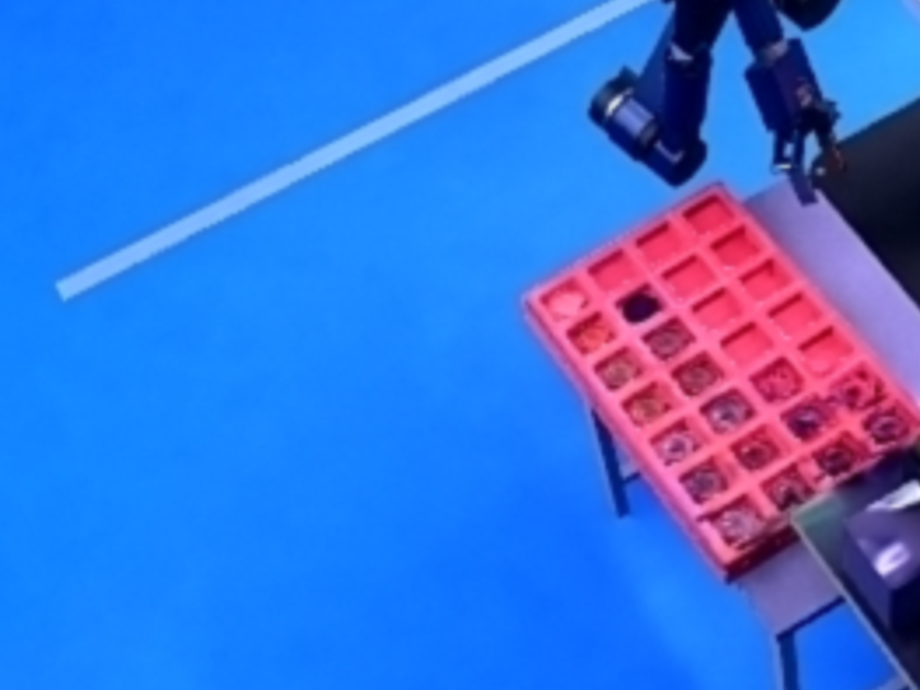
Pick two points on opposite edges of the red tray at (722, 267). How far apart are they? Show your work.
True size: about 35.9 cm
Edge pixels: (623, 440), (818, 292)
Size in pixels = sqrt((818 - 623)^2 + (440 - 292)^2) = 245 px
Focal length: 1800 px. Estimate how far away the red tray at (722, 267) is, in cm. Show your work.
Distance from the camera = focal length * true size / size in pixels = 1800 * 35.9 / 245 = 263.8 cm
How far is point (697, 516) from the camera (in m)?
2.41
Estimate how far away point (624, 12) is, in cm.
384.1
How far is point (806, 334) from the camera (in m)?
2.55
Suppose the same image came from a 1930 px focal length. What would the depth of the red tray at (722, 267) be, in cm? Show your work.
Distance from the camera = focal length * true size / size in pixels = 1930 * 35.9 / 245 = 282.8 cm
